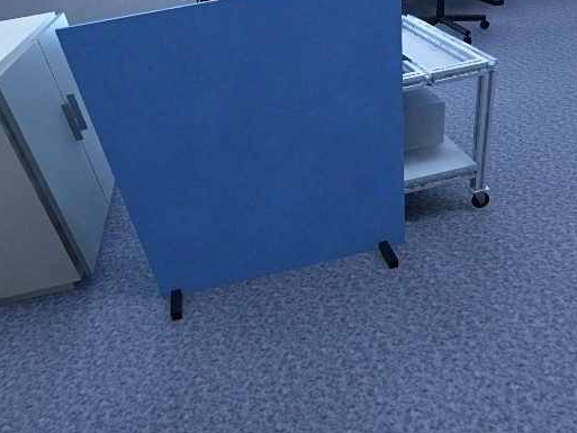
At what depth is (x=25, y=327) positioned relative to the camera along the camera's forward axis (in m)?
1.555

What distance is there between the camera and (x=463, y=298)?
4.523ft

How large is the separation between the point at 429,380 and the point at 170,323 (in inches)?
29.80

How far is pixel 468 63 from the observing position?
142.5cm

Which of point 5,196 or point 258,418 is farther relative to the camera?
point 5,196

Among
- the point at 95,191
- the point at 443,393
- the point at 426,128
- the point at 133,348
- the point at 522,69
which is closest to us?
the point at 443,393

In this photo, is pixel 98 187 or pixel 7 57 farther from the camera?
pixel 98 187

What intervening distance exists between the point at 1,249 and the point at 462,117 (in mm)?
1962

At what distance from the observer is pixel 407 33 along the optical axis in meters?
1.874

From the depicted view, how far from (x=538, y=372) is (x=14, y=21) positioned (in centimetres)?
215.6

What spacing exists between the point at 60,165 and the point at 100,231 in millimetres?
335

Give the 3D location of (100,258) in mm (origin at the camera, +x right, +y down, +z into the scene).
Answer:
(-681, 151, 1802)

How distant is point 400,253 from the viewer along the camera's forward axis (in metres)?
1.576

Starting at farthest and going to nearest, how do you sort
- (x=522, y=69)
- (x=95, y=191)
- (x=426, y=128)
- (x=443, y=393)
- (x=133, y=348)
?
(x=522, y=69), (x=95, y=191), (x=426, y=128), (x=133, y=348), (x=443, y=393)

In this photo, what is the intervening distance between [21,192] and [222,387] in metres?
0.809

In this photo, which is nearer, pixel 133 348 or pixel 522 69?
pixel 133 348

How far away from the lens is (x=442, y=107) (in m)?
1.657

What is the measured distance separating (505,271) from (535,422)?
49.0 cm

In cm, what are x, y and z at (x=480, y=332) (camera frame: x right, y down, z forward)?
(50.5, 30.4, 127.4)

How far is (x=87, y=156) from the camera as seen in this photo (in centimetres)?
187.7

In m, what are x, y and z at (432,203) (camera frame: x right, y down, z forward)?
(0.527, -0.049, 1.778)

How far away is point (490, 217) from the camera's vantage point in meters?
1.658

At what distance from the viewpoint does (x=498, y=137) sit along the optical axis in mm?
2099
